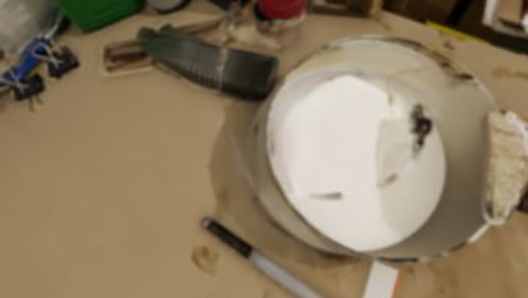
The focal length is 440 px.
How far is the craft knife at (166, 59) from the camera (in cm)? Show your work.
Real span ≈ 15.7 cm
Edges: (106, 49), (274, 77)
Apparent span = sqrt((274 - 106)^2 + (77 - 49)^2) = 170 px
Depth = focal length * real span / apparent span = 440 * 15.7 / 170 = 40.6 cm
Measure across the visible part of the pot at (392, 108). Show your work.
Real span ≈ 15.7 cm
Edges: (363, 258), (378, 35)
Apparent span = sqrt((378 - 363)^2 + (258 - 35)^2) = 224 px
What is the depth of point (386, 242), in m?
0.316
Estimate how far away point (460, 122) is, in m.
0.314
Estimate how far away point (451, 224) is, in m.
0.289
